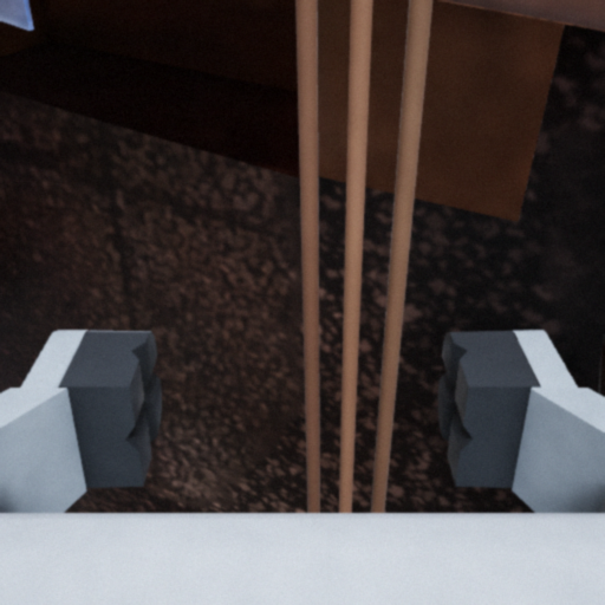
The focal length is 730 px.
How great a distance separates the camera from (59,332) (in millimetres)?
108

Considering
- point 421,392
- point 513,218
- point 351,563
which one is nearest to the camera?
point 351,563

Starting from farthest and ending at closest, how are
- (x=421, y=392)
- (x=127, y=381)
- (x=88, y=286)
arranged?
(x=88, y=286) → (x=421, y=392) → (x=127, y=381)

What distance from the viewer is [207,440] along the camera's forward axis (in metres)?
0.949

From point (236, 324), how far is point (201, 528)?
2.404ft

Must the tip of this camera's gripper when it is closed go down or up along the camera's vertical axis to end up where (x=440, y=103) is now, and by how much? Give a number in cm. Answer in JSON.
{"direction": "up", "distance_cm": 12.3}

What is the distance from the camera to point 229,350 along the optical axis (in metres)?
0.824

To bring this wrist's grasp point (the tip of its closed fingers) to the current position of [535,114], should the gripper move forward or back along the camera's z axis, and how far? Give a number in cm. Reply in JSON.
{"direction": "forward", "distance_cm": 27.9}

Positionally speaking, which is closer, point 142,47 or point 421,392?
point 142,47

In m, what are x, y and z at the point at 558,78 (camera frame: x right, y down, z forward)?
(0.175, -0.153, 0.498)

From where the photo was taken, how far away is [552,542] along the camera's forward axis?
0.200 ft

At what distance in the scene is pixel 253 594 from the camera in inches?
2.22

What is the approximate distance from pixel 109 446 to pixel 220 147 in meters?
0.444

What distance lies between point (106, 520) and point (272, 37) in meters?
0.556

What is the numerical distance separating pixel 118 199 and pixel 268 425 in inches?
12.45

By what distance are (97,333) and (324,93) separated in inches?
14.27

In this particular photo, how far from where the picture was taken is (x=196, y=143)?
52.9 centimetres

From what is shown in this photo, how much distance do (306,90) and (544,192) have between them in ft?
1.632

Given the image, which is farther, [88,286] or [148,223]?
[88,286]

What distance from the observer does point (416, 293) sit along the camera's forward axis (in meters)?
0.657

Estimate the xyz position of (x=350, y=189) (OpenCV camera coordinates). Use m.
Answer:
(0.006, -0.014, 0.093)

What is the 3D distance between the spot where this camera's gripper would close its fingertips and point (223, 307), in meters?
0.676

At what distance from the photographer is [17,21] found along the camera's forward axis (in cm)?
11.8

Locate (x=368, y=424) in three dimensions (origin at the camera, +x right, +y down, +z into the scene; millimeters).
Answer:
(71, 132, 788)

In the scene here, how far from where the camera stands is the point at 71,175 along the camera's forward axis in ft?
2.557

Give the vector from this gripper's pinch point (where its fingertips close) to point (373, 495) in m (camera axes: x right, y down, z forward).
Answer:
(0.013, 0.024, 0.010)
